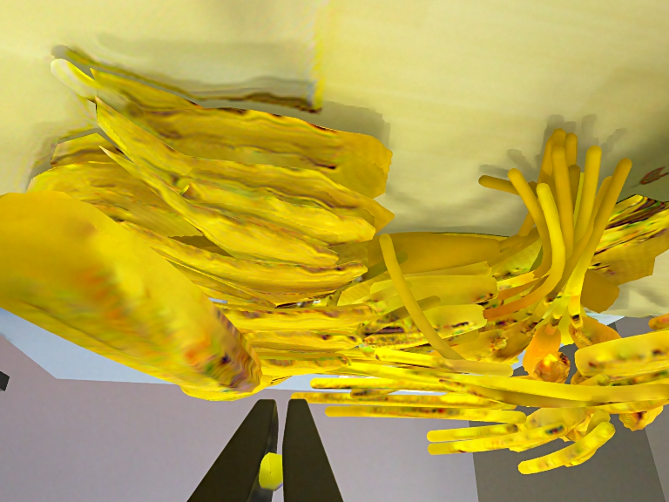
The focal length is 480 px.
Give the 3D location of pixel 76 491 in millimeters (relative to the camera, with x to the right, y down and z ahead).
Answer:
(-669, 624, 1252)

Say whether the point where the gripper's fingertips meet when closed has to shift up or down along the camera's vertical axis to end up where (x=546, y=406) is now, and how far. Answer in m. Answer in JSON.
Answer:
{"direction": "down", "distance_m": 0.038}

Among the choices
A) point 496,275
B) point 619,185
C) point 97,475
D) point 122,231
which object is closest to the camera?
point 122,231

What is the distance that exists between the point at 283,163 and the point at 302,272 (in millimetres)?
50

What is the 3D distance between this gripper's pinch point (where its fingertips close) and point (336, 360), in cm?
14.0

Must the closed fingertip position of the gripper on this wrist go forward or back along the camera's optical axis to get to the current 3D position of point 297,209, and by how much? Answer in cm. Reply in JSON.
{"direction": "forward", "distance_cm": 8.9}

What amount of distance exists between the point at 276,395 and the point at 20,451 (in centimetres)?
68.6

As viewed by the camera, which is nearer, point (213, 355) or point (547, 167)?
point (213, 355)

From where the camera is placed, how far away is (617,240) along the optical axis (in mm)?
291

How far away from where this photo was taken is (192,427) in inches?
54.88

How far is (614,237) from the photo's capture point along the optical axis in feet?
0.95

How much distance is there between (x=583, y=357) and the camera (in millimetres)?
243

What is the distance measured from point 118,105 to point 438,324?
21.0 centimetres

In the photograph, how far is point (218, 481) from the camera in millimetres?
85

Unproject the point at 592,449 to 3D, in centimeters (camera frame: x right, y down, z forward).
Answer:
(11.7, 9.0, 22.0)

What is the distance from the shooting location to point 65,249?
64 millimetres

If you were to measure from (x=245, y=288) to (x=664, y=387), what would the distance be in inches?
7.46

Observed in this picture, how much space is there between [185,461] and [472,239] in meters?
1.31

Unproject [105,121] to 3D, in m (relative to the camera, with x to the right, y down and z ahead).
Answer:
(-0.090, -0.051, 0.191)

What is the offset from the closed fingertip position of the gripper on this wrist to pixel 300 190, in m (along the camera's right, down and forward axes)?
(-0.003, -0.061, 0.094)

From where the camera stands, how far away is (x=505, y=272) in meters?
0.34

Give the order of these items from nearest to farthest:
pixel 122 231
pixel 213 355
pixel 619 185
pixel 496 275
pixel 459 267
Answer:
pixel 122 231 → pixel 213 355 → pixel 619 185 → pixel 459 267 → pixel 496 275

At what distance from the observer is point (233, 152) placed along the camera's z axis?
21.7 cm

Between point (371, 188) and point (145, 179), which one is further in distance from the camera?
point (371, 188)

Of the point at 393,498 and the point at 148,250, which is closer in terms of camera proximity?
the point at 148,250

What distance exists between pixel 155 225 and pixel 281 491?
1.32 m

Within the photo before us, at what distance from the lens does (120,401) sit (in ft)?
4.51
